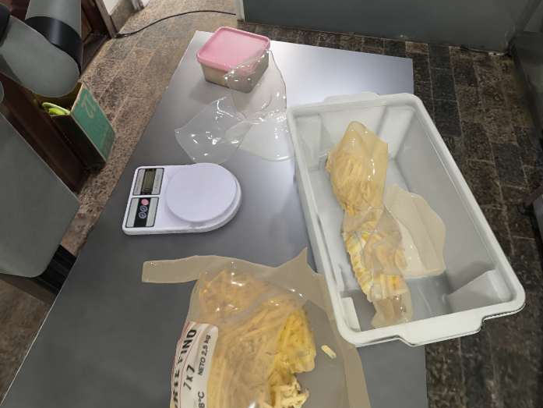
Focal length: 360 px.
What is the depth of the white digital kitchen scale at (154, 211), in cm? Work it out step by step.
Physical size ≈ 22.6 cm
Edges: (128, 200), (241, 196)
Apparent size = √((241 − 128)² + (200 − 196)²) = 113 px
Depth = focal length × physical size / apparent size = 360 × 22.6 / 113 = 72.0 cm
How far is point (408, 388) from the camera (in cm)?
57.1
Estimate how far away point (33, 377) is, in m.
0.561
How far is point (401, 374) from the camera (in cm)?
58.1
